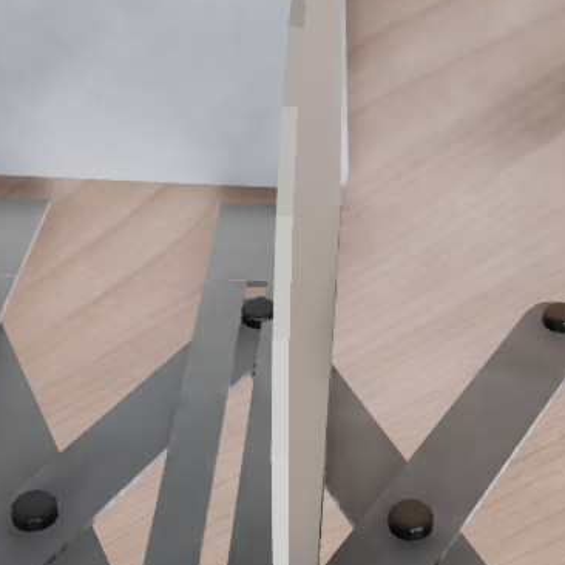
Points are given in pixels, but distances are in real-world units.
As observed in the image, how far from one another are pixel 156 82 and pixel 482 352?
95 mm

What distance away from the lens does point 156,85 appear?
0.272 m

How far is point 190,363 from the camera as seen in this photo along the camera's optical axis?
9.44 inches

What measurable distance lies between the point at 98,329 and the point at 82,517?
0.102 m

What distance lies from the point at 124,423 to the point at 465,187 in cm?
9.3

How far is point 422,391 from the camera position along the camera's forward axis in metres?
0.313

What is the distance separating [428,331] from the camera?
304mm

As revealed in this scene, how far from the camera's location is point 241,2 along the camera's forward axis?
0.856ft

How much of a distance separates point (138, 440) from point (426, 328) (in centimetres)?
9.6

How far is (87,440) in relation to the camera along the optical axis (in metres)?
0.226

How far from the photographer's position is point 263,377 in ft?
0.774

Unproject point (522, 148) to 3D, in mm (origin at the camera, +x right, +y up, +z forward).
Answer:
(49, 27, 277)

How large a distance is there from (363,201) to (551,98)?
1.77 inches

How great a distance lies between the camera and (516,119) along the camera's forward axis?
274 millimetres

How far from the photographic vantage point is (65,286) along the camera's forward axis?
11.96 inches

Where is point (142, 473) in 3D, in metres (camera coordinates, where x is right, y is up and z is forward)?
(-0.021, -0.029, 0.220)

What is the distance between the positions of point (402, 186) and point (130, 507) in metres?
0.109

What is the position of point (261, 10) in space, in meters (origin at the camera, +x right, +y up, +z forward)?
(-0.004, 0.052, 0.261)
